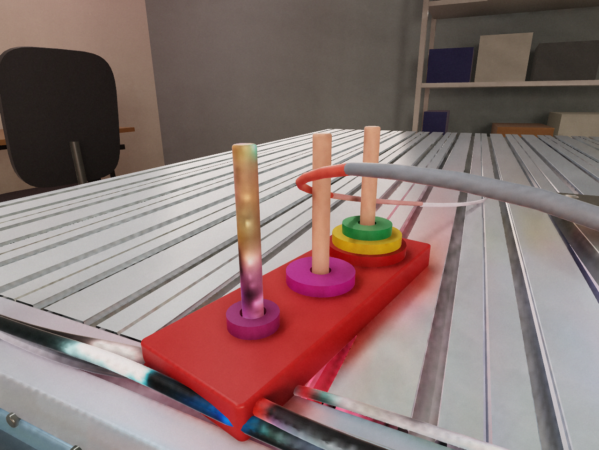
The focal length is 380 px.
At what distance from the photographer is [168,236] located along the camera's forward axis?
308 millimetres

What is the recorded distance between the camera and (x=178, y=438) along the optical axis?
125 millimetres

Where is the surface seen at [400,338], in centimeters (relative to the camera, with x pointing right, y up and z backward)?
(4.7, -5.2, -17.6)

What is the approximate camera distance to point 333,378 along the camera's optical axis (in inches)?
6.45

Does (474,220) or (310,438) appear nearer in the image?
(310,438)

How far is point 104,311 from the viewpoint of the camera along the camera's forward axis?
7.89 inches

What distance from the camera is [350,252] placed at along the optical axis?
21.8cm

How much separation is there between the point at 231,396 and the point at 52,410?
0.077 metres

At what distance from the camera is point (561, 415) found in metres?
0.135

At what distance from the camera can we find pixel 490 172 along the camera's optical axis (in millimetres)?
551

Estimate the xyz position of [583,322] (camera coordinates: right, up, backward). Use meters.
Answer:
(0.139, -0.048, -0.187)

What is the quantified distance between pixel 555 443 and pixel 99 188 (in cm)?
49.5

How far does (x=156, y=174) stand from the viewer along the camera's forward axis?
1.828ft

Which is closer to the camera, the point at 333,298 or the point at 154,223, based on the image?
the point at 333,298

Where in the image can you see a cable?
(578, 209)

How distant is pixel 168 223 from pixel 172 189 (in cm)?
12.2

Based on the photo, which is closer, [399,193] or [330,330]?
[330,330]

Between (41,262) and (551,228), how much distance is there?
393 millimetres
